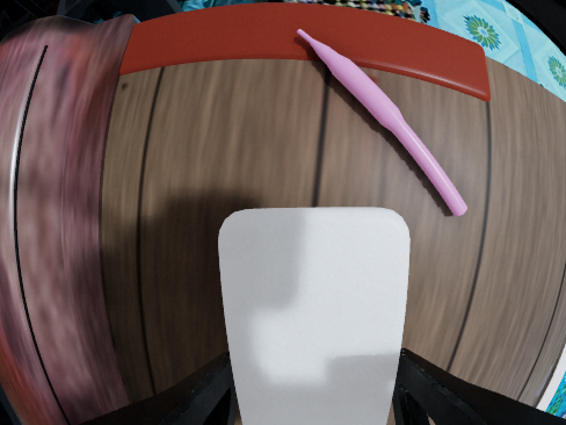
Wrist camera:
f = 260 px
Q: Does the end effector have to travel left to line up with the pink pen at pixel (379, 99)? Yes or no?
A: No
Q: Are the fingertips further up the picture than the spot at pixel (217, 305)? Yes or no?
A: No.
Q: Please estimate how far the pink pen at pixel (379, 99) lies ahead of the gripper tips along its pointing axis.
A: Approx. 43 millimeters.
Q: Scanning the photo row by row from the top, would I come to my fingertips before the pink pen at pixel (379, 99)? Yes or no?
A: No.
